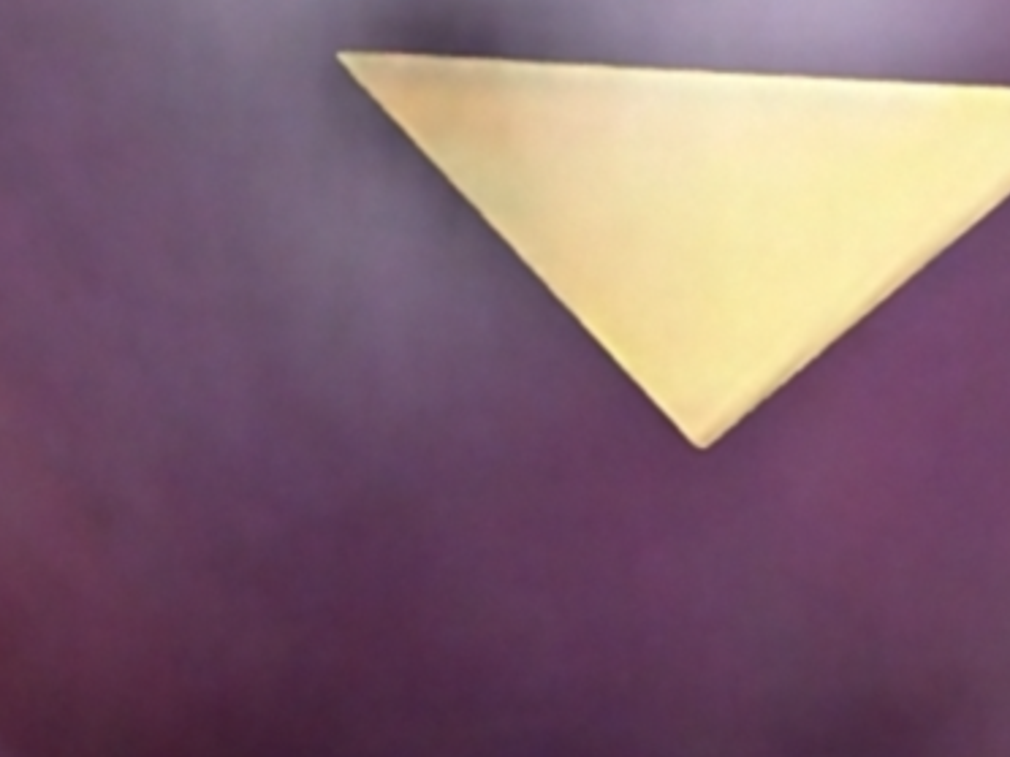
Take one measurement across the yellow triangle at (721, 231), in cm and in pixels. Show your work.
Physical span ≈ 3.3 cm
Endpoints: (710, 444), (730, 71)
Apparent span = √((730 - 710)² + (444 - 71)²) = 374 px
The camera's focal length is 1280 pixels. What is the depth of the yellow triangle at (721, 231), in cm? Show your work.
Depth = focal length · physical span / apparent span = 1280 · 3.3 / 374 = 11.3 cm
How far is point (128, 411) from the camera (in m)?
0.123
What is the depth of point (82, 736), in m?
0.137
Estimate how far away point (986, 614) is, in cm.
13.4
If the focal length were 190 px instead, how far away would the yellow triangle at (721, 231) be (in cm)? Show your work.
Depth = focal length · physical span / apparent span = 190 · 3.3 / 374 = 1.7 cm
